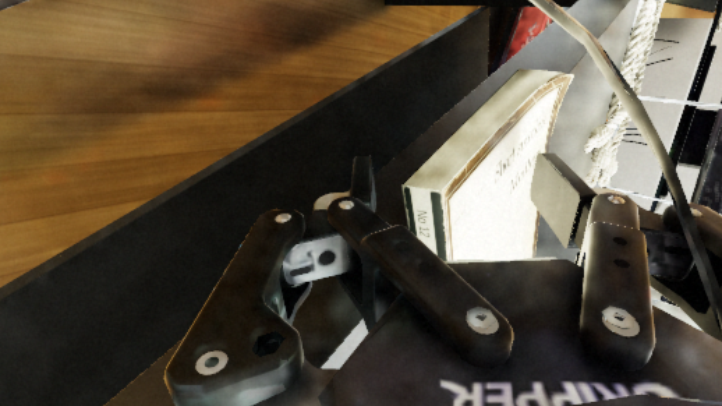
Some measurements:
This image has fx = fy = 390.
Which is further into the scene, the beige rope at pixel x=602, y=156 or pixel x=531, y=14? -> pixel x=531, y=14
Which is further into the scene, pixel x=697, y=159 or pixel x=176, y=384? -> pixel x=697, y=159
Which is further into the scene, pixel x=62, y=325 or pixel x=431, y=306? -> pixel x=62, y=325
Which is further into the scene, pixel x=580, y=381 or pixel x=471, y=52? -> pixel x=471, y=52
